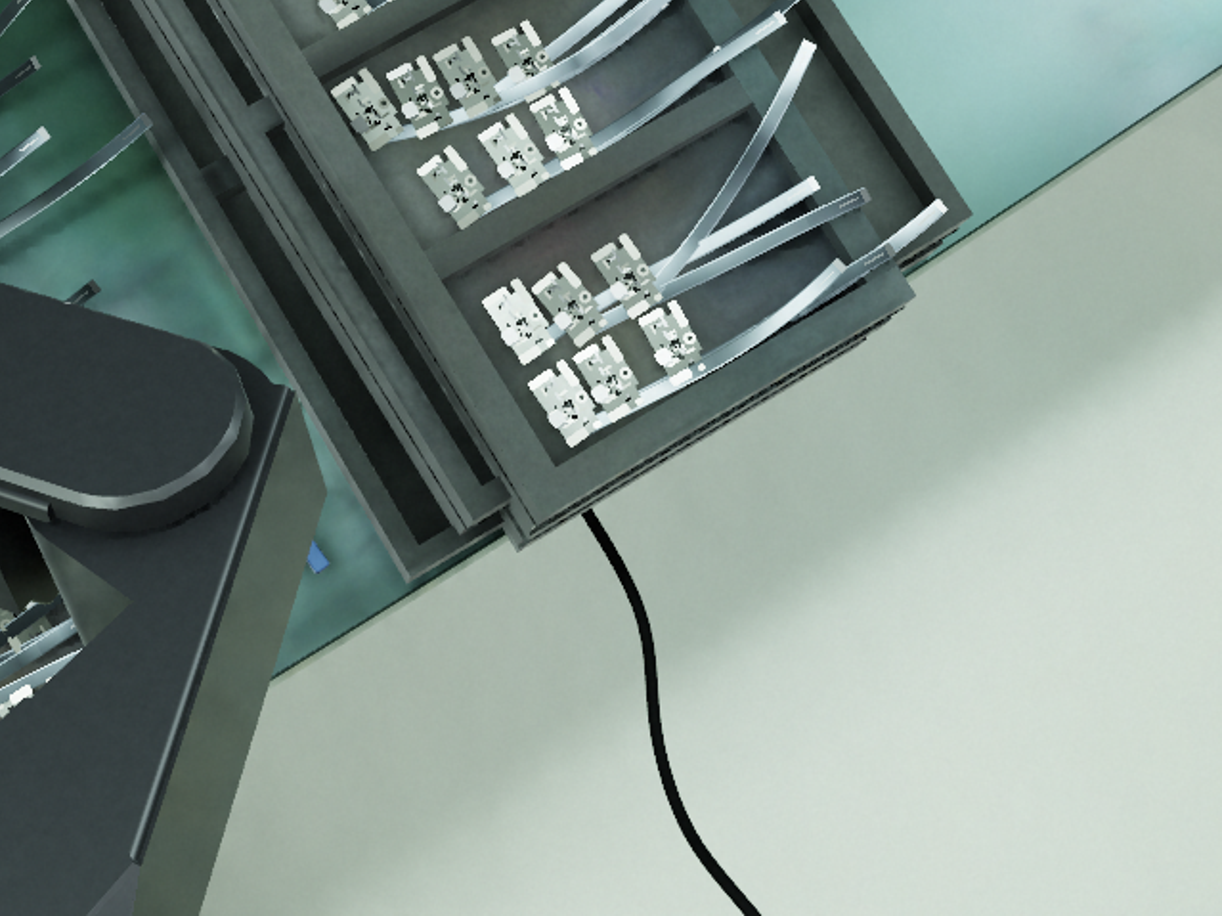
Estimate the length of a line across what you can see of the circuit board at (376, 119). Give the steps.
Physical size ≈ 3.8 cm
Edges: (345, 80), (394, 141)
Size in the image = √((394 − 345)² + (141 − 80)²) = 78 px
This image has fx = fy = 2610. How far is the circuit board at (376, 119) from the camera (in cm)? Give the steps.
Depth = focal length × physical size / size in the image = 2610 × 3.8 / 78 = 127.2 cm
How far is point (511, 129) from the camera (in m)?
1.27
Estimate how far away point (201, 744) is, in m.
0.88
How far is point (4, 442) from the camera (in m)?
0.93
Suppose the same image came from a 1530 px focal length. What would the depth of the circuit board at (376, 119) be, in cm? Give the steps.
Depth = focal length × physical size / size in the image = 1530 × 3.8 / 78 = 74.5 cm
